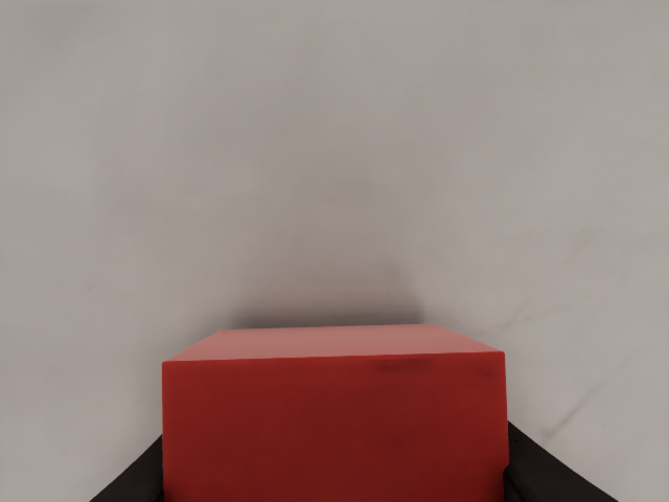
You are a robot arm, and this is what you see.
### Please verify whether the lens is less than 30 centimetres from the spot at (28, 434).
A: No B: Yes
B

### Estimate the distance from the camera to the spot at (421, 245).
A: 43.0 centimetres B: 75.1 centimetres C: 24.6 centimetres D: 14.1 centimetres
D

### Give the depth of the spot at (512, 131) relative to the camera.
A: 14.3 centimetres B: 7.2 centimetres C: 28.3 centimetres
A

